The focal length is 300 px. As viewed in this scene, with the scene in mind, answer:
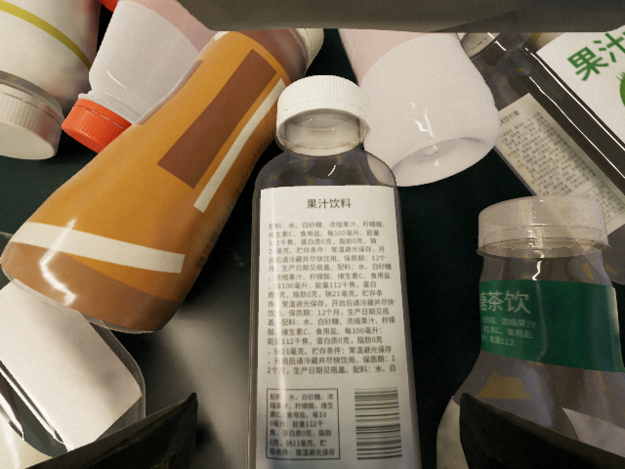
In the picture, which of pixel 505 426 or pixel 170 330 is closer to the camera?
pixel 505 426

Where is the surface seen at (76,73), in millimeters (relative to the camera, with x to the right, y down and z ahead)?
(-116, -79, 145)

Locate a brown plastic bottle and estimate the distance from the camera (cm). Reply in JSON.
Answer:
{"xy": [105, 270], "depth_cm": 9.3}

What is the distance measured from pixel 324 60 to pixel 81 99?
12.7 centimetres

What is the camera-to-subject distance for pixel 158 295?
0.105m

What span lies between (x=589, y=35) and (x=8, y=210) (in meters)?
0.281

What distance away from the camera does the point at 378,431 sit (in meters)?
0.084

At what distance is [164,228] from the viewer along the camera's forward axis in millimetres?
103

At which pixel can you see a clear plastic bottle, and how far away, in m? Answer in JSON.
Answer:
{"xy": [337, 294], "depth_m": 0.091}

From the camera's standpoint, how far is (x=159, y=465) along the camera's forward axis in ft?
0.232

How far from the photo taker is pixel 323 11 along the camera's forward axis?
16mm

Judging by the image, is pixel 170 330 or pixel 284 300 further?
pixel 170 330

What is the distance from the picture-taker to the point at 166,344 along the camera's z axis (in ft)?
0.464

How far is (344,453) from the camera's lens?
0.270ft

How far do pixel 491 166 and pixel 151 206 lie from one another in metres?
0.166

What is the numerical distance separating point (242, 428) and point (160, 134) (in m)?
0.128

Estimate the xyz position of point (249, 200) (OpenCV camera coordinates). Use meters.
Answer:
(-0.034, -0.018, 0.158)

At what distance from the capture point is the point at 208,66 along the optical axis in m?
0.120
